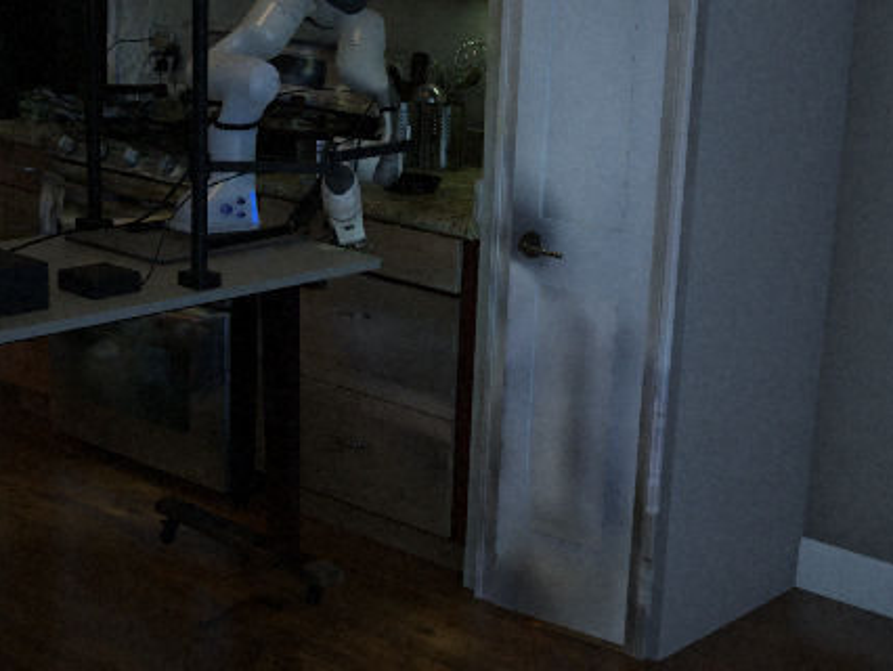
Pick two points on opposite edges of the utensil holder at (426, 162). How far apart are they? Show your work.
Real size: about 11.8 cm
Edge pixels: (421, 136), (465, 136)
Size in the image = 465 - 421 = 44 px
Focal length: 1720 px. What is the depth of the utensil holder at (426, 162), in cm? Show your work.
Depth = focal length * real size / size in the image = 1720 * 11.8 / 44 = 461.3 cm
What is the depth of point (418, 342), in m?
4.141
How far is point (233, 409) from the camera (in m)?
4.554
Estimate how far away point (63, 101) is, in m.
5.312
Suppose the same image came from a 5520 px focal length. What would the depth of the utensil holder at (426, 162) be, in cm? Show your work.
Depth = focal length * real size / size in the image = 5520 * 11.8 / 44 = 1480.4 cm
